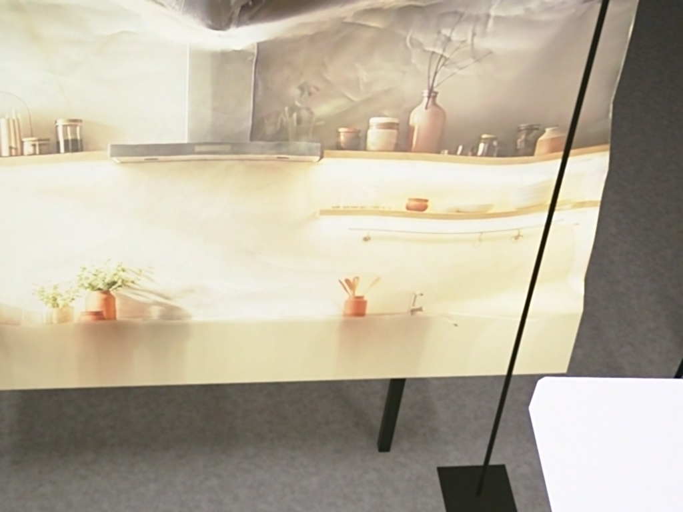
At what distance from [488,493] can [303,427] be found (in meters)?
0.669

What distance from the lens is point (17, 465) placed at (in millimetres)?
4060

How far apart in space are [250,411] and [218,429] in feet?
0.447

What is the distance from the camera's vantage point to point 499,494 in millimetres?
4174

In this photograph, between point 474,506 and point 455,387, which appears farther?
point 455,387

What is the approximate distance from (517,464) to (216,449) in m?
1.032

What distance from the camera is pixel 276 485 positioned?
161.89 inches

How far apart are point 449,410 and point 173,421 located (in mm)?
973

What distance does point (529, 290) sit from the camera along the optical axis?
3.612 meters

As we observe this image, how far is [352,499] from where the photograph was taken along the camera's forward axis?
4105 mm

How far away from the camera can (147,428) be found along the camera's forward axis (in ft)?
13.851

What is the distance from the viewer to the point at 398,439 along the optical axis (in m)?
4.303

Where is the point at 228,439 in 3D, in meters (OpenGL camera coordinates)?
(-0.384, -0.622, -4.227)

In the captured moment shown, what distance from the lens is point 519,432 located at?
438.5cm

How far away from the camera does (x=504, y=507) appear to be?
4140 millimetres

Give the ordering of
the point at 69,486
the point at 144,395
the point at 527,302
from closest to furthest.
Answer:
the point at 527,302 < the point at 69,486 < the point at 144,395

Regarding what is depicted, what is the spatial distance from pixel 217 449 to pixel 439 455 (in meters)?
0.760

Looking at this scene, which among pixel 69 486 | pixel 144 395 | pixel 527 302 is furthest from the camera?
pixel 144 395

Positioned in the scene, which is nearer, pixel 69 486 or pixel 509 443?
pixel 69 486

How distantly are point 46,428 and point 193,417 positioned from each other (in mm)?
491

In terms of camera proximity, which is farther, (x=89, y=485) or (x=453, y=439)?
(x=453, y=439)

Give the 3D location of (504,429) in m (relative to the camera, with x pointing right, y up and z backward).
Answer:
(0.575, -0.610, -4.388)

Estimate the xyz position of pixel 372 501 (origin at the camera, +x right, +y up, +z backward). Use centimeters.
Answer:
(10.2, -80.9, -411.0)
